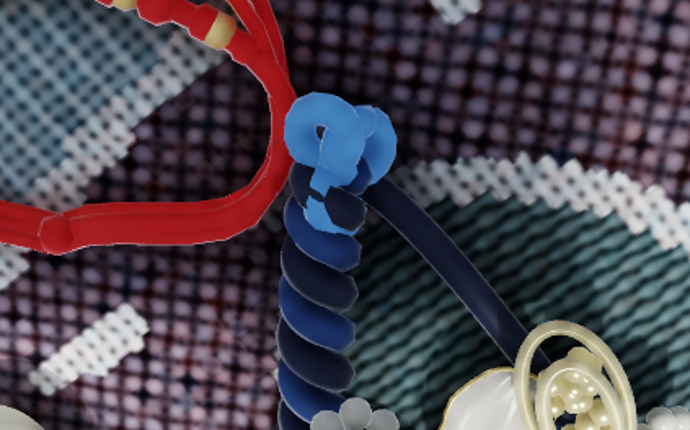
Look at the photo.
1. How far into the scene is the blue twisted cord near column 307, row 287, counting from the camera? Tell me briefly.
The depth is 12.7cm.
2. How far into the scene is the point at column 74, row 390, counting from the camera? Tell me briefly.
The depth is 14.6cm.
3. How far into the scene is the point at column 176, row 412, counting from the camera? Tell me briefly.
The depth is 14.8cm.
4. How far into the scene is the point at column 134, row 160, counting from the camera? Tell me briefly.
The depth is 13.4cm.
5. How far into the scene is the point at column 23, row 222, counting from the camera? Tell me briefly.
The depth is 13.3cm.
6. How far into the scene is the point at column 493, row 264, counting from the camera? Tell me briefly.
The depth is 13.9cm.
